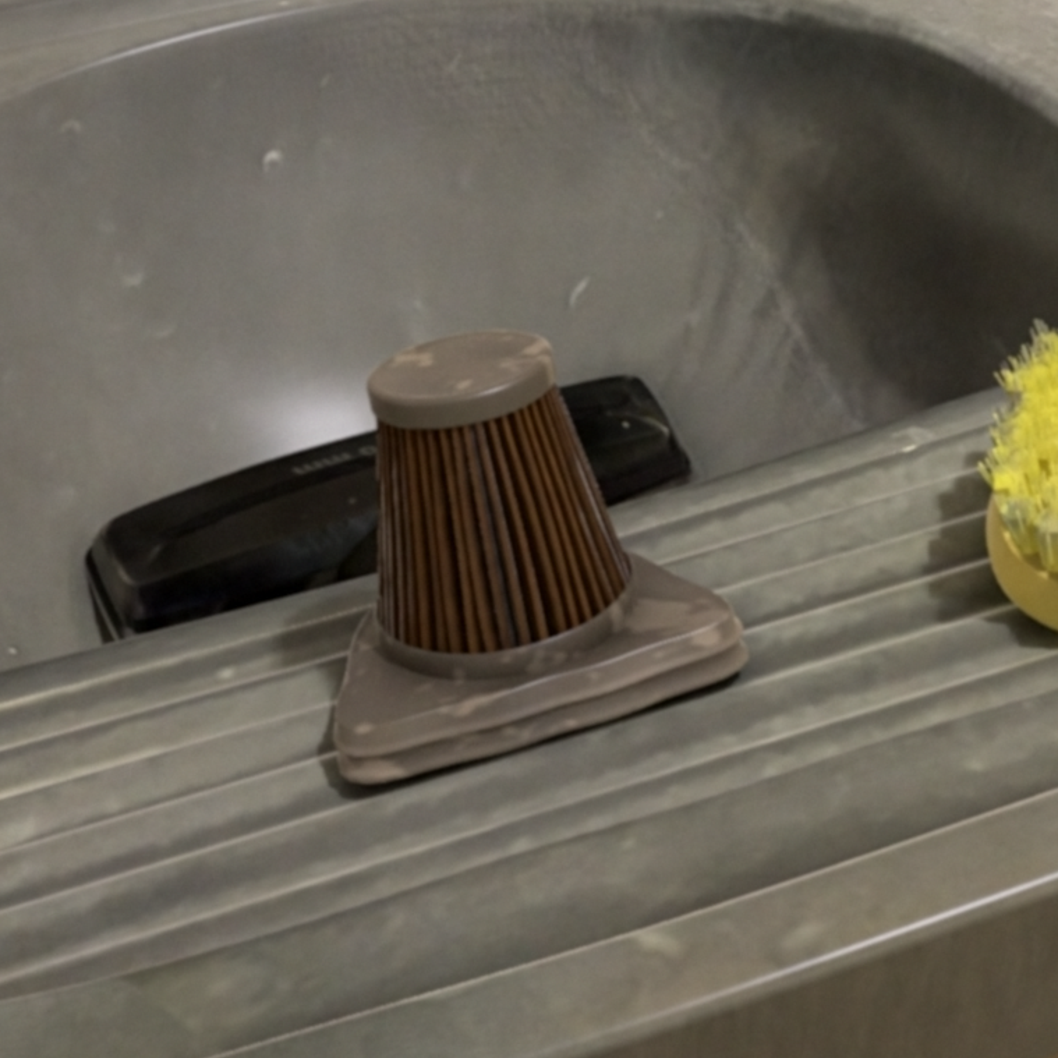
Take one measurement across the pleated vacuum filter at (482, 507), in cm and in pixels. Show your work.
Actual span ≈ 10.6 cm
Edges: (431, 340), (552, 735)
Apparent span = √((552 − 431)² + (735 − 340)²) = 413 px
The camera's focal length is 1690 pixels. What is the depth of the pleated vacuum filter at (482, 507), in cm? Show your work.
Depth = focal length × actual span ÷ apparent span = 1690 × 10.6 ÷ 413 = 43.4 cm
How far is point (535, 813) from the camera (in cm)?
39.6
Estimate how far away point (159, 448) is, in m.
0.713
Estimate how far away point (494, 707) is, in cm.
41.6
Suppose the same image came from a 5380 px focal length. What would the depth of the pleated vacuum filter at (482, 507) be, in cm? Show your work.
Depth = focal length × actual span ÷ apparent span = 5380 × 10.6 ÷ 413 = 138.1 cm
